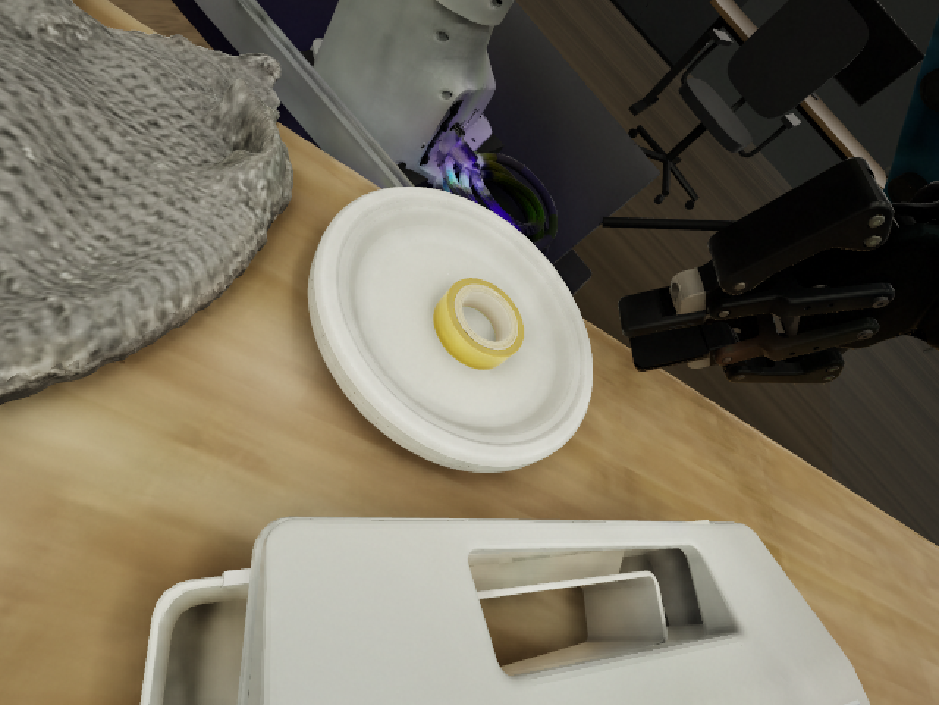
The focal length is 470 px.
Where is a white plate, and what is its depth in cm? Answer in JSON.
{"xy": [354, 273], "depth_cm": 21.1}
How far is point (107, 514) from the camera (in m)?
0.14
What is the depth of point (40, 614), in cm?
12.6
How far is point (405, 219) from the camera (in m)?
0.24
